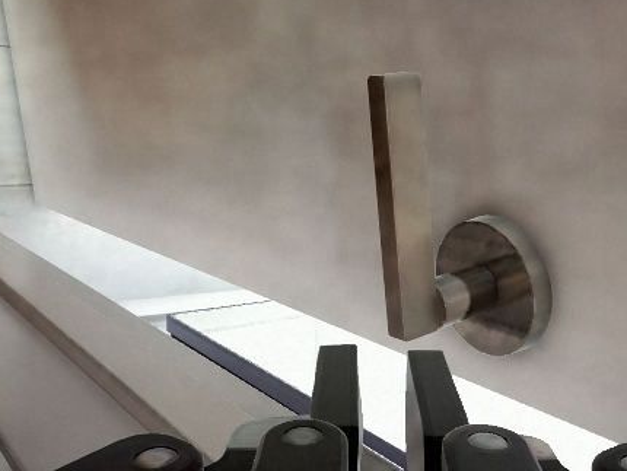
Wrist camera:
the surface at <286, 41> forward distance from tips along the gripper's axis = 14.7 in
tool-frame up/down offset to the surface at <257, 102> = 1.8 in up
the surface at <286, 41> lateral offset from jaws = 1.8 in to the left
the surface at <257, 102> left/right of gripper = left
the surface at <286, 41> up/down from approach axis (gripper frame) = 3.4 in up
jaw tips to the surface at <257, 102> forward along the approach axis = 16.3 in
